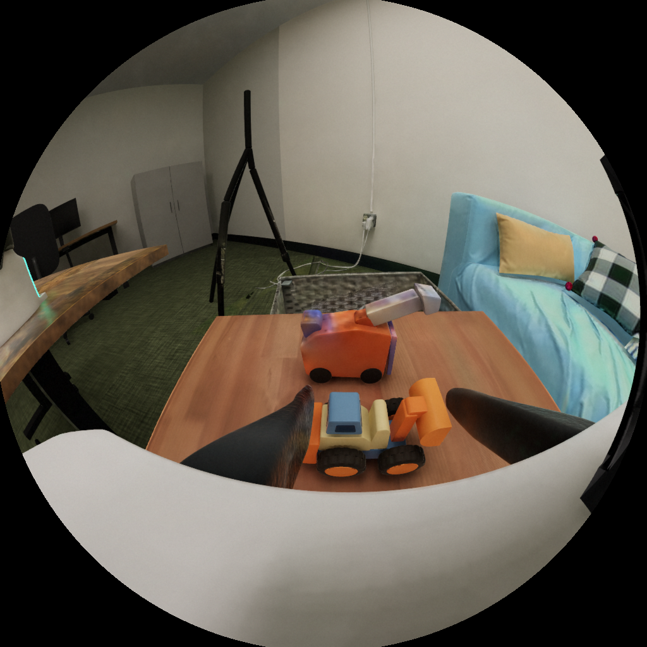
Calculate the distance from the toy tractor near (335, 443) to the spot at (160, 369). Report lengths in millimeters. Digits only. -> 1049
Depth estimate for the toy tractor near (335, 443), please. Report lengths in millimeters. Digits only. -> 132
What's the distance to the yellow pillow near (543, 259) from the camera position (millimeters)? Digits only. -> 496
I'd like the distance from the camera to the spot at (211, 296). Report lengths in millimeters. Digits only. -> 1307
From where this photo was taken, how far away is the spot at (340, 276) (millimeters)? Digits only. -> 739
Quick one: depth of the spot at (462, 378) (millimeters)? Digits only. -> 213
